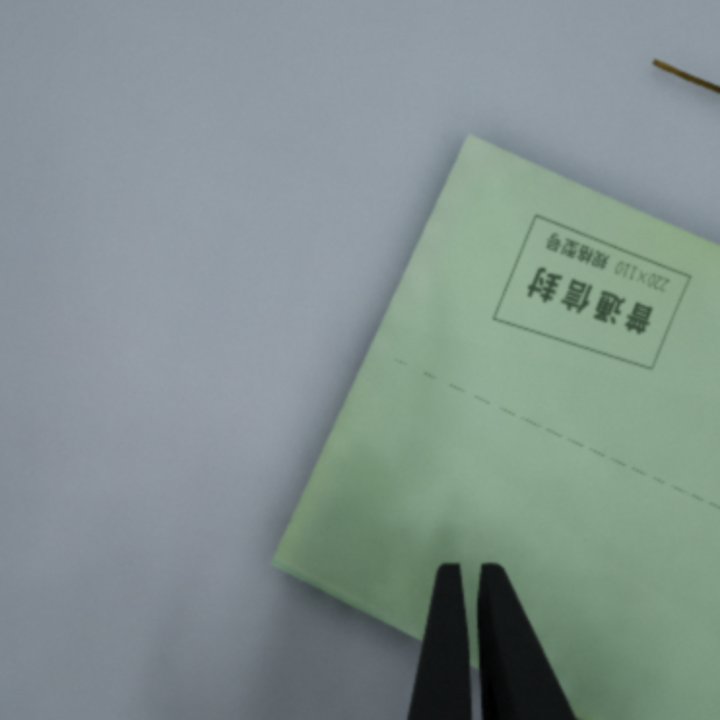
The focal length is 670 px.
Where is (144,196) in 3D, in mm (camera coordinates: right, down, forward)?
(-50, -38, 159)

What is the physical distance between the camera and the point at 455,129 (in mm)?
153

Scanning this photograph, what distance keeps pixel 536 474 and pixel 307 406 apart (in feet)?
0.18

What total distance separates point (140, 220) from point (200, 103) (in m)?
0.03

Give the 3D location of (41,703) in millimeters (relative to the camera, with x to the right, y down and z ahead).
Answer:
(-72, 78, 163)

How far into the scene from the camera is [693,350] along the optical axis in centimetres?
14.5

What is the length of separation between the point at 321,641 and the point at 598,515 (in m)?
0.07

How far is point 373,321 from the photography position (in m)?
0.16

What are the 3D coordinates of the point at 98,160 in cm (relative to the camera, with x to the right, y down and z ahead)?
(-6.1, -4.7, 15.9)

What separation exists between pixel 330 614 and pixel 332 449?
38 millimetres

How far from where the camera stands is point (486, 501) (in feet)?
0.48

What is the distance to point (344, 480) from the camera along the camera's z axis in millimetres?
152

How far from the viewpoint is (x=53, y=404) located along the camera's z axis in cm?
16.1

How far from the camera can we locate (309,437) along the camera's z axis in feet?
0.52

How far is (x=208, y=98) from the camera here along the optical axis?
0.16m

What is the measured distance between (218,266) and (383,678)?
0.10 meters

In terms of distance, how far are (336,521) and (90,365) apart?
0.221 ft

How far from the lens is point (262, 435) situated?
0.16 metres
